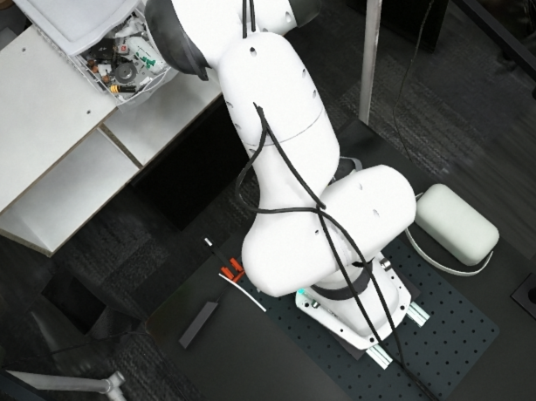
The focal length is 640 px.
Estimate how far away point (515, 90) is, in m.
2.28
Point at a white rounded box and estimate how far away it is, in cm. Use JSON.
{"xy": [464, 238], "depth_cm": 117.1}
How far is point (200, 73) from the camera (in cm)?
76.1
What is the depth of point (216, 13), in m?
0.74
